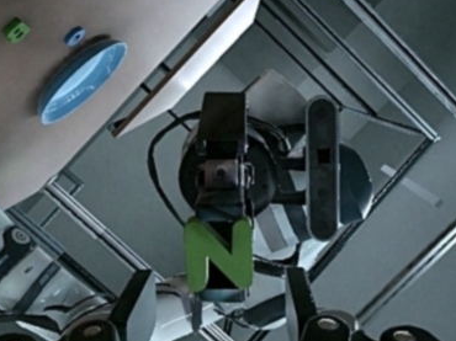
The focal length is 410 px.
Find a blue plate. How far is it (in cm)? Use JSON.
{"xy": [80, 88], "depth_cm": 80.6}
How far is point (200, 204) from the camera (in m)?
0.181
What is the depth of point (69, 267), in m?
1.823
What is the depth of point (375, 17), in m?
1.343
